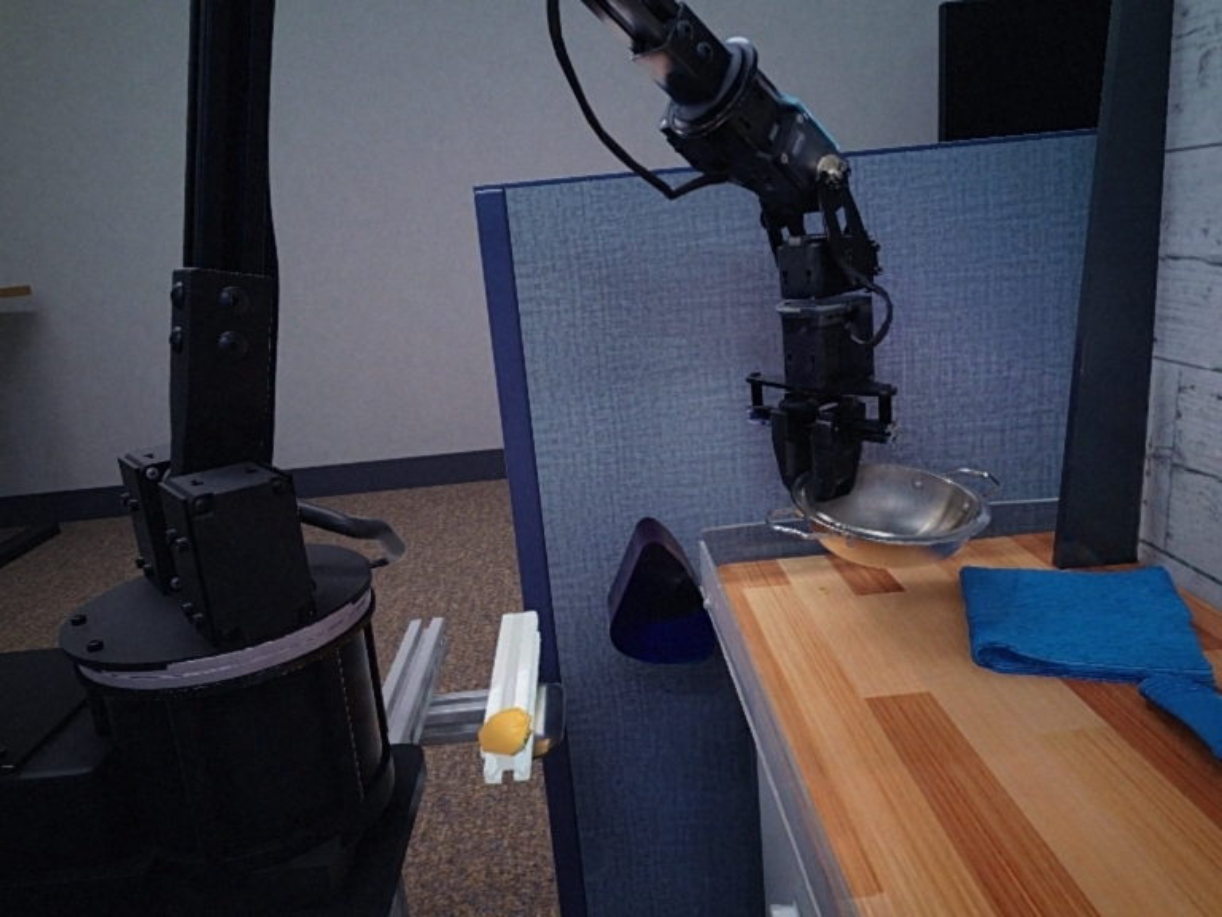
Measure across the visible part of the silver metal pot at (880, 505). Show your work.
Physical span ≈ 10.1 cm
Edge pixels: (779, 508), (987, 522)
Span in pixels = √((987 − 779)² + (522 − 508)²) = 208 px
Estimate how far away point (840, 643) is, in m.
0.440
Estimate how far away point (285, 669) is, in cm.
26.6
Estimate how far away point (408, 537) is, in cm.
229.9
